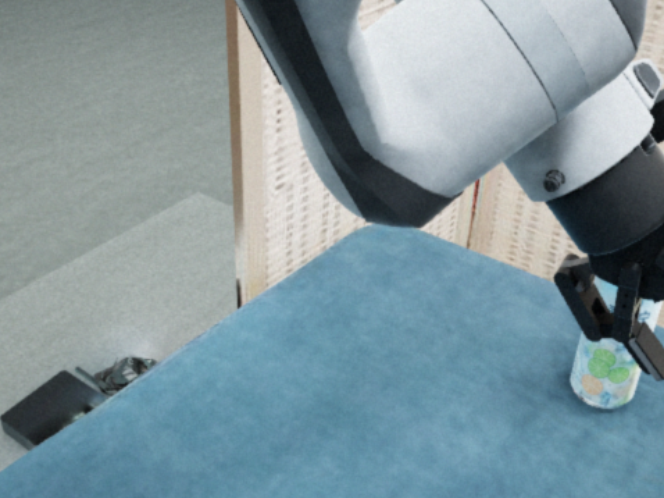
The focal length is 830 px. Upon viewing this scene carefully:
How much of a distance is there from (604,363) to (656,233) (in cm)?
21.8

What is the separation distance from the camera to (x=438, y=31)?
0.382 m

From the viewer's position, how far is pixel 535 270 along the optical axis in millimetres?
1269

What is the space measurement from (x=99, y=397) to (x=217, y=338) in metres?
1.010

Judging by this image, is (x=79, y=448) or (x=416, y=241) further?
(x=416, y=241)

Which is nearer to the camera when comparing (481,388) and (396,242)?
(481,388)

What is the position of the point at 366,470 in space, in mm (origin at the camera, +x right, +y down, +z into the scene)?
(27, 176, 661)

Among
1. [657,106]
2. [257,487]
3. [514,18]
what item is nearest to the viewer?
[514,18]

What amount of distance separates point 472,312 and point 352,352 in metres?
0.140

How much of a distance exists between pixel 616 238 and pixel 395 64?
0.195 metres

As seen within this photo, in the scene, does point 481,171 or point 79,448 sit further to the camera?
point 79,448

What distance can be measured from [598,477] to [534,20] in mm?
424

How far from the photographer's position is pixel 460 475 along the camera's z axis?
0.660 m

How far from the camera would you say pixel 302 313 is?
32.52 inches

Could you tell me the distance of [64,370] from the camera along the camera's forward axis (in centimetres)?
176.7

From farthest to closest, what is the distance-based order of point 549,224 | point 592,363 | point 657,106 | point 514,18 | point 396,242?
point 549,224 → point 396,242 → point 592,363 → point 657,106 → point 514,18

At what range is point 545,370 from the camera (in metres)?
0.766

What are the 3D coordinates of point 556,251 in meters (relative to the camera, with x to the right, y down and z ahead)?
(0.333, 0.003, 1.233)

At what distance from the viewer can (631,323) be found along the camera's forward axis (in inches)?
21.85

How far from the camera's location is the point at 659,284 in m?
0.528

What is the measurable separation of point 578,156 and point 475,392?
1.047 feet

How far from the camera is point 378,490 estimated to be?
2.116 feet

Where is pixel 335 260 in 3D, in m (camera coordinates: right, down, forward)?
(0.004, 0.013, 0.905)
